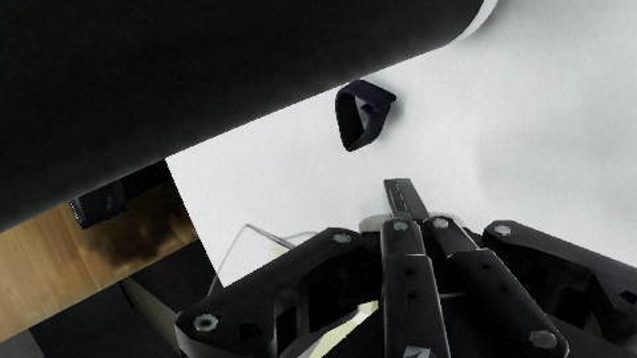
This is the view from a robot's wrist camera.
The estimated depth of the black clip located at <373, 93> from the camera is 0.19 metres.
